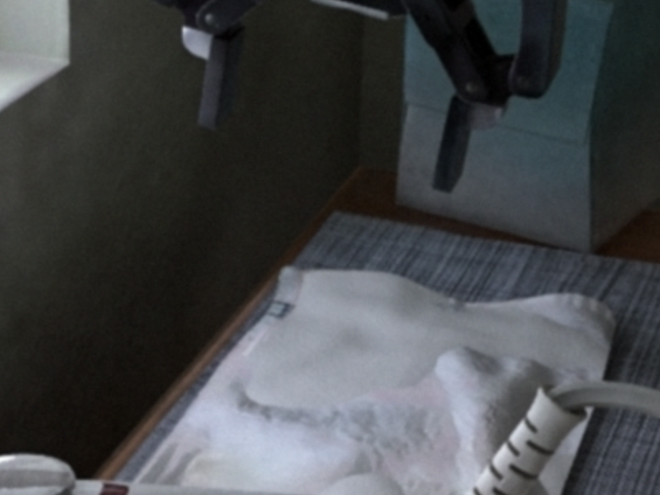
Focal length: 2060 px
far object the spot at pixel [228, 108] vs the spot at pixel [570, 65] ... The spot at pixel [570, 65]
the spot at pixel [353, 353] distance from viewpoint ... 89.2 centimeters
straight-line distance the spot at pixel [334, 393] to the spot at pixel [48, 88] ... 18.7 centimeters
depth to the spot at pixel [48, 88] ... 90.0 centimeters
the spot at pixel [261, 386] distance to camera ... 85.7 centimeters
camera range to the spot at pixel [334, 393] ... 85.0 centimeters
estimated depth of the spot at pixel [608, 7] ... 97.4 centimeters
